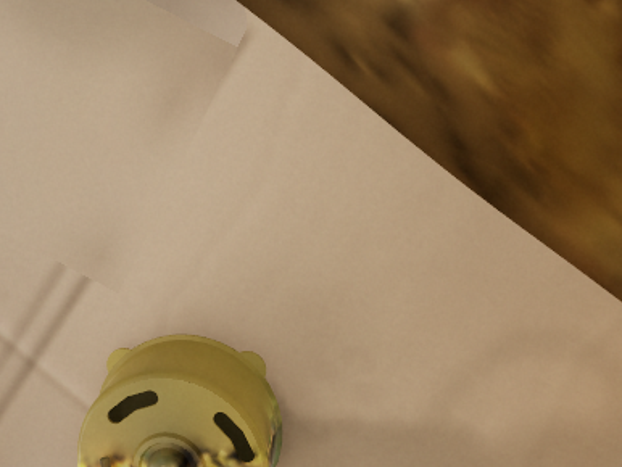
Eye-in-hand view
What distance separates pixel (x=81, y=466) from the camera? ~16 centimeters
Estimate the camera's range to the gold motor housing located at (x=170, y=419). ~16 centimeters
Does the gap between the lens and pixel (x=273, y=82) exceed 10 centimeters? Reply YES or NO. YES
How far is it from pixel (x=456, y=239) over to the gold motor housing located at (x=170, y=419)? ~13 centimeters
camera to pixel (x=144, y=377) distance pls ~15 centimeters
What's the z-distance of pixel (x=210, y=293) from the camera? ~19 centimeters
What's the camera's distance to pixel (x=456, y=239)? ~19 centimeters
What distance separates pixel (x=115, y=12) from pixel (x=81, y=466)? ~18 centimeters
